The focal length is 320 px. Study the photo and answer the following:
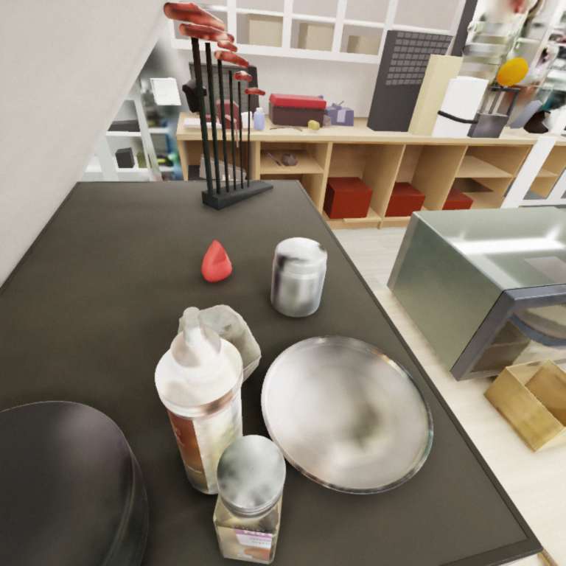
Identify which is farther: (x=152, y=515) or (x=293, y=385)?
(x=293, y=385)

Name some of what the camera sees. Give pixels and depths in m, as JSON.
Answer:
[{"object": "shallow silver bowl", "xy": [330, 404], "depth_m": 0.276}, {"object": "golden-brown box", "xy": [526, 392], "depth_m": 0.680}, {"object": "silver can", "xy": [307, 278], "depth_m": 0.336}]

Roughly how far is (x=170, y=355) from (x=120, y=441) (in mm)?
71

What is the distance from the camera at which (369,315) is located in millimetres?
384

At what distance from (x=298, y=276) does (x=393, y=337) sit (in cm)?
13.1

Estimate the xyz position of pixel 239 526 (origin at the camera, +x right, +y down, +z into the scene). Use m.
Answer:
(-0.021, 0.121, 0.157)

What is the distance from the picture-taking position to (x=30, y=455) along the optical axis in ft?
0.590

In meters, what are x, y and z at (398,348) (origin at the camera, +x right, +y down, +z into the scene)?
(0.126, 0.071, 0.347)

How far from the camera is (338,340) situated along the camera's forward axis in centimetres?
31.3

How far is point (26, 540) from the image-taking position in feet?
0.496

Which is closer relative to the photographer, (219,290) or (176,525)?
(176,525)

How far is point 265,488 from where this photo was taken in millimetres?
147

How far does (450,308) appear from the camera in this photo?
78.8cm

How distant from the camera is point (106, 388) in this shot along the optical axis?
11.18 inches

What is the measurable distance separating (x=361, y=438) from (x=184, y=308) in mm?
233

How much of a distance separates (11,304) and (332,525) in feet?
1.283

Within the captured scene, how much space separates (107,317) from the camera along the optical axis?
35.0 cm

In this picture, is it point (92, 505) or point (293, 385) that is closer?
point (92, 505)
